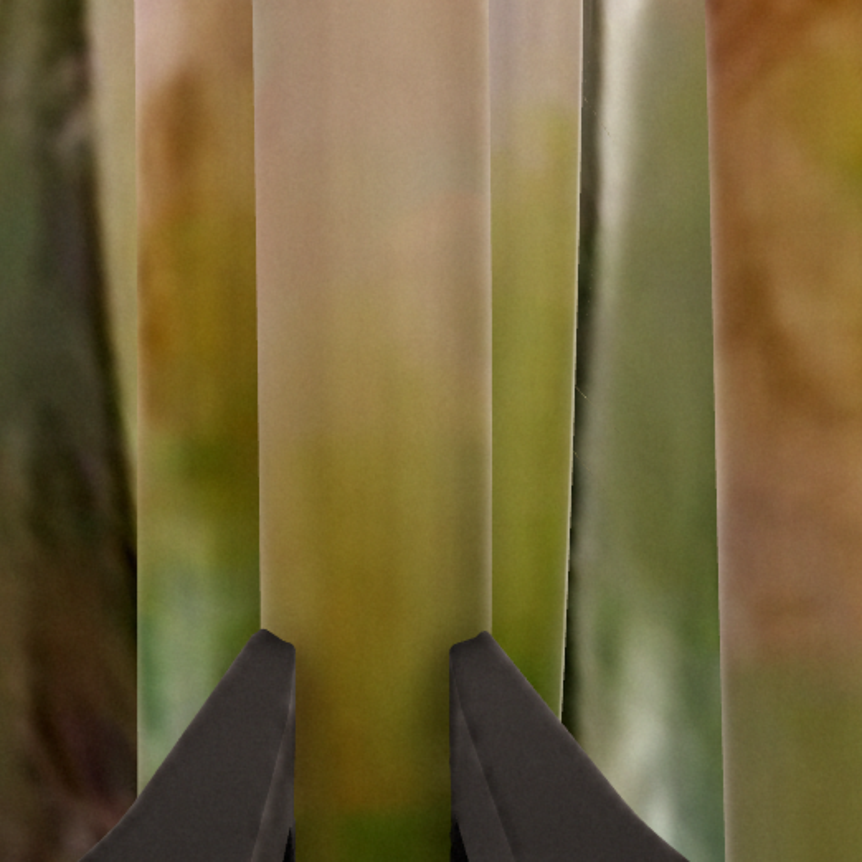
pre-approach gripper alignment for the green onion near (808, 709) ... 39 millimeters to the right / 12 millimeters down
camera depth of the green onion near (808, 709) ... 127 millimeters
